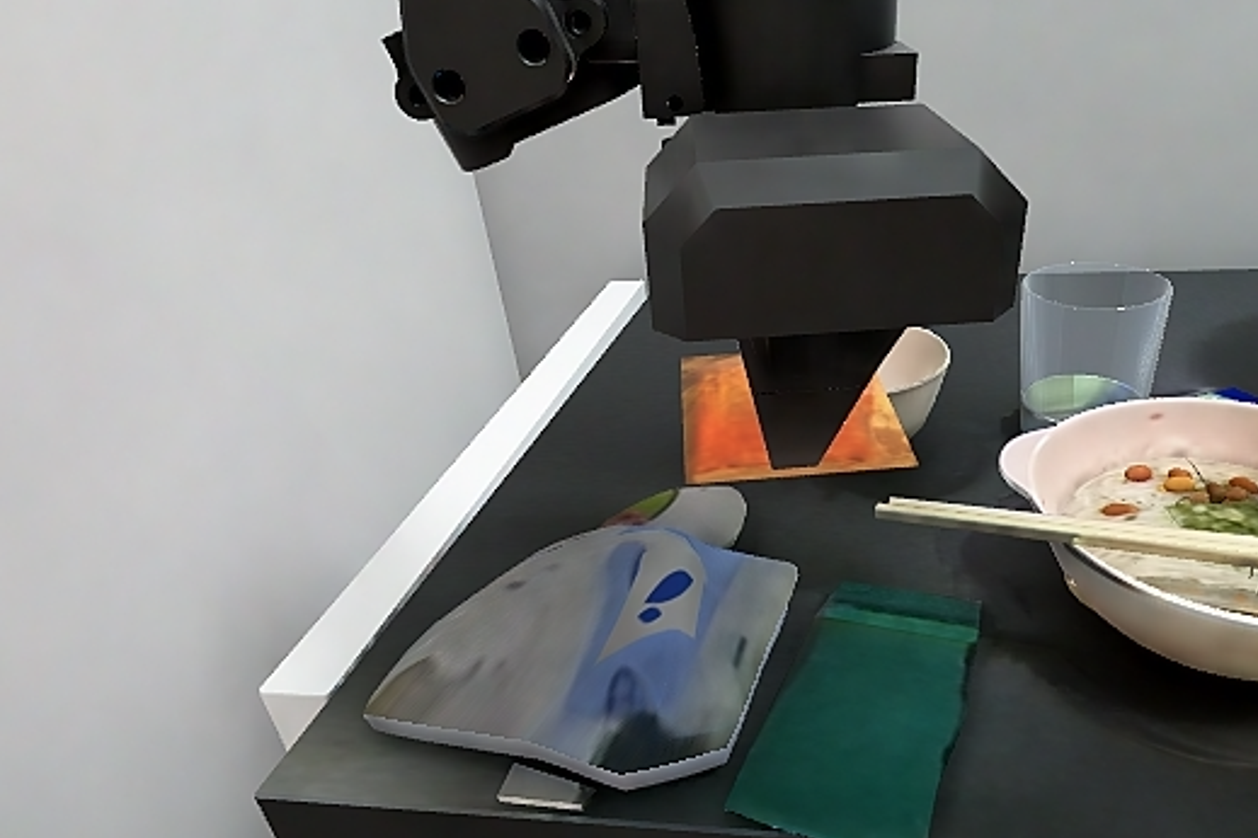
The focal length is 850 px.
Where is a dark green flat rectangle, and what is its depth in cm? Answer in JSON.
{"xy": [876, 783], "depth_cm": 29.2}
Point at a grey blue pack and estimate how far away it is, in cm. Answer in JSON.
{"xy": [653, 679], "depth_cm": 29.0}
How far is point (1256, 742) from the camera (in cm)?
29.8
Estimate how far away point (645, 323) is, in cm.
70.7
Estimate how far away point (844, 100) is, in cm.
18.6
